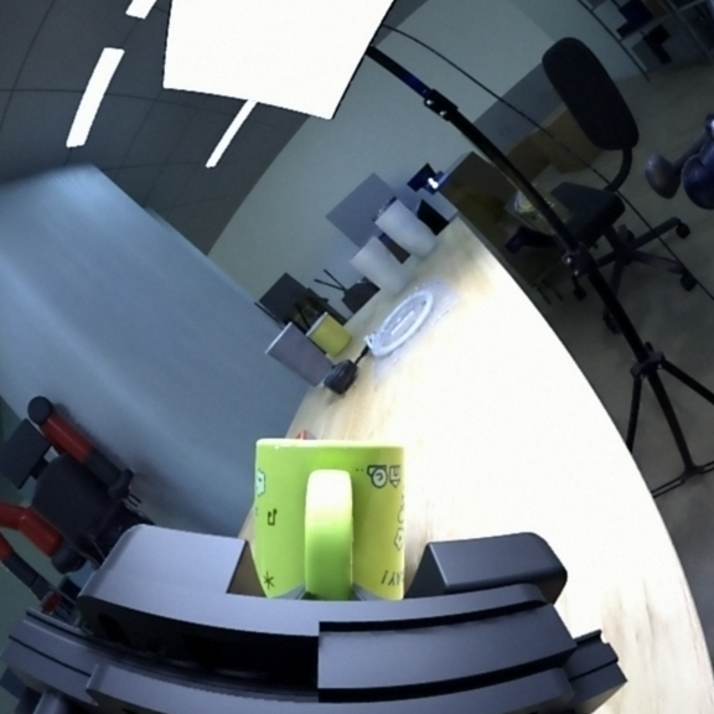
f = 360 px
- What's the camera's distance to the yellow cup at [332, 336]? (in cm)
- 83.7 centimetres
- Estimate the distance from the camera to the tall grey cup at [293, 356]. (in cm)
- 71.3 centimetres
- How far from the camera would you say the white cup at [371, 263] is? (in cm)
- 77.1 centimetres
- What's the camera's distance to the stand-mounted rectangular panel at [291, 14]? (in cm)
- 26.9 centimetres
